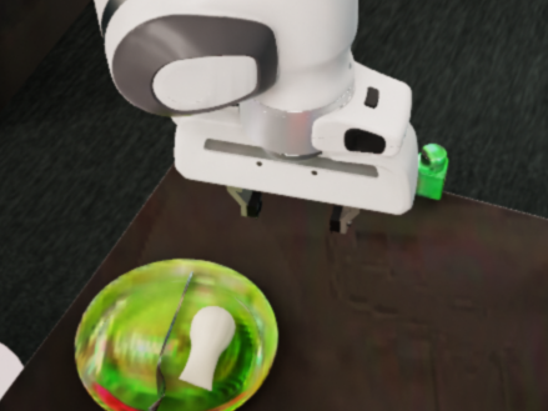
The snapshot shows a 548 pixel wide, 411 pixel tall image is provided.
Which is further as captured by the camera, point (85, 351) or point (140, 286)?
point (140, 286)

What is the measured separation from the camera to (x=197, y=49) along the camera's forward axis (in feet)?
2.018

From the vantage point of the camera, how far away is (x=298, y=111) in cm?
69.2

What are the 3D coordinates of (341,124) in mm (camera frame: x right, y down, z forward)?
(49, -59, 702)

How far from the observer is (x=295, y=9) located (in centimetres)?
62.6

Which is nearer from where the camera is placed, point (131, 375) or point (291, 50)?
point (291, 50)

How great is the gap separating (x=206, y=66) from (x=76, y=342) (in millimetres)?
359

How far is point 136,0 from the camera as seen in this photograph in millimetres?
627

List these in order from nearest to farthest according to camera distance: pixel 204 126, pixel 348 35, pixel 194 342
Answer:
pixel 348 35
pixel 204 126
pixel 194 342

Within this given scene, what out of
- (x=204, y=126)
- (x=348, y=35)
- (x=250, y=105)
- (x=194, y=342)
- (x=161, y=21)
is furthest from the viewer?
(x=194, y=342)

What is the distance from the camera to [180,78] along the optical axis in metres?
0.630

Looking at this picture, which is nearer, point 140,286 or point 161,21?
point 161,21

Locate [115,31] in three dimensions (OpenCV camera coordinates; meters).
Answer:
(-0.104, -0.113, 0.630)

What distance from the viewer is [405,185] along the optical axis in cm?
74.9

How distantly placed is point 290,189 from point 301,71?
0.148 metres

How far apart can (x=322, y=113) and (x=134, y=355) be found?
32.8 cm

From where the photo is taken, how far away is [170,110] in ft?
2.123

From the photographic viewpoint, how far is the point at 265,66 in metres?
0.641

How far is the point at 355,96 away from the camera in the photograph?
71.8cm

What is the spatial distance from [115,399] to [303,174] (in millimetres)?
270

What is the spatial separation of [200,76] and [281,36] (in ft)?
0.200

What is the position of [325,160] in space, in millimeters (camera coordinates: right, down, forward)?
(41, -36, 760)

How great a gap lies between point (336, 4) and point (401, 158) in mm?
149
